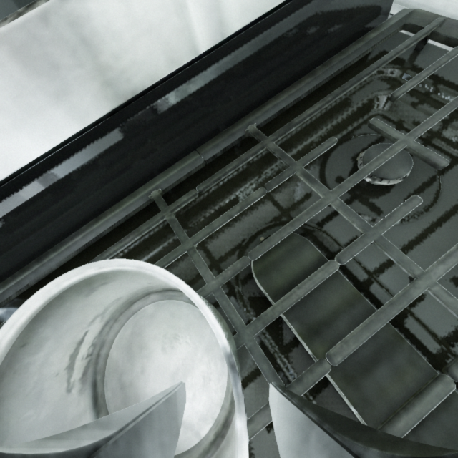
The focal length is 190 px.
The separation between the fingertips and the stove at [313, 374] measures 0.088 m.
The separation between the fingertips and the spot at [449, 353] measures 0.229 m.
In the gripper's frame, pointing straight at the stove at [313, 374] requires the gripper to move down.
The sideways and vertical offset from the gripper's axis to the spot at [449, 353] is 0.209 m to the right and 0.055 m down.
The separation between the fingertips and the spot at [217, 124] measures 0.279 m.
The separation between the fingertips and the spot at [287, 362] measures 0.135 m.
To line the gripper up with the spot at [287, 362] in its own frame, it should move 0.062 m to the right and 0.079 m down.
